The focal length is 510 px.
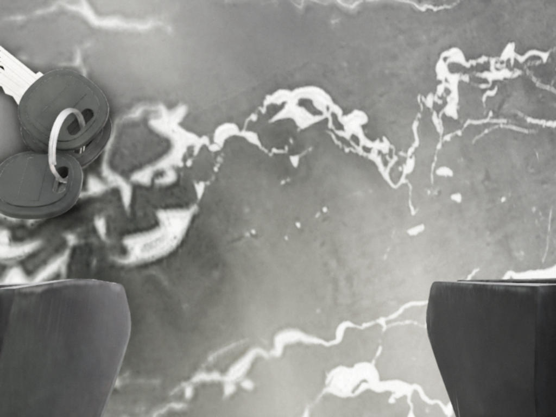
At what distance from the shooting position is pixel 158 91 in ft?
0.623

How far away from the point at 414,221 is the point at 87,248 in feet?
0.409

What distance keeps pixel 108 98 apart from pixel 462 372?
5.95 inches

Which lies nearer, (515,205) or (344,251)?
(344,251)

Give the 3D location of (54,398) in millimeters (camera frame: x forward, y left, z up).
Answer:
(70, 30, -26)

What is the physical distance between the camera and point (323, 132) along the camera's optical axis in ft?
0.670

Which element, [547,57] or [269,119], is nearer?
[269,119]

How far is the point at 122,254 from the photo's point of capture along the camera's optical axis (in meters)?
0.178

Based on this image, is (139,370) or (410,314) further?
(410,314)

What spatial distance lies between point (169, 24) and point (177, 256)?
88mm

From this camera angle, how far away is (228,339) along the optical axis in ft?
0.598

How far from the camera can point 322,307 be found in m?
0.193

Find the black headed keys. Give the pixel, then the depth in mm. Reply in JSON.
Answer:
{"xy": [51, 134], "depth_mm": 155}

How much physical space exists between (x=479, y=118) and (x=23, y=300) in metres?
0.207

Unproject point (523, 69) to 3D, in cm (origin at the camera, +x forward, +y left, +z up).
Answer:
(23.4, -11.2, 6.3)

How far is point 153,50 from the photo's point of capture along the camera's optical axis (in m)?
0.192

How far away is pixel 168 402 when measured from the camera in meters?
0.174

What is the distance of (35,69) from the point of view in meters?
0.180
